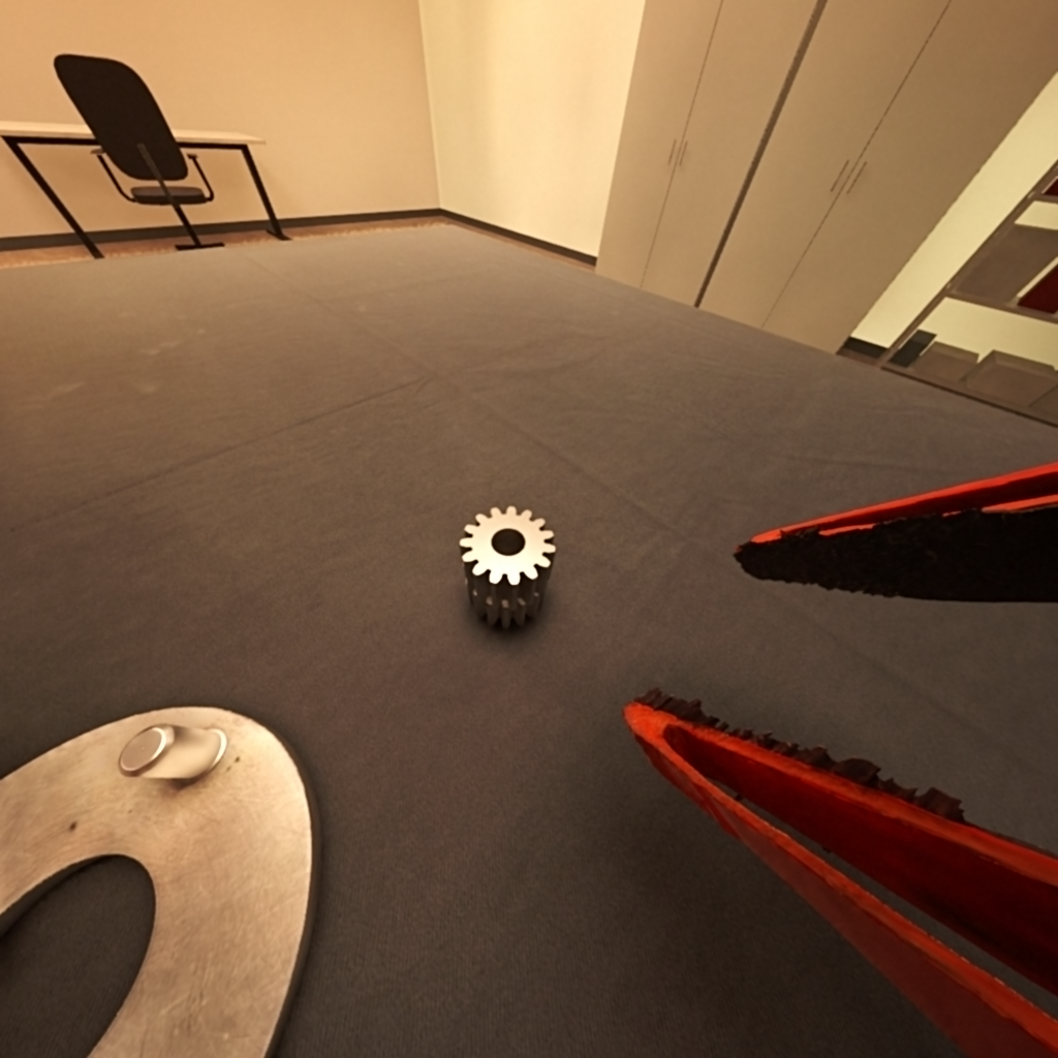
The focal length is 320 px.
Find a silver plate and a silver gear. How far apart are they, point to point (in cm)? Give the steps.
Silver plate: pixel (192, 804), depth ≈ 11.5 cm
Silver gear: pixel (509, 561), depth ≈ 13.5 cm
Gap across the image ≈ 14.1 cm
Depth gap = 13.5 − 11.5 = 2.0 cm
Distance = √(gap across the image² + depth gap²) = √(14.1² + 2.0²) = 14.2 cm
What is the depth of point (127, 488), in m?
0.210
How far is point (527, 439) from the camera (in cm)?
27.1
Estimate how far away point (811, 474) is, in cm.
26.9
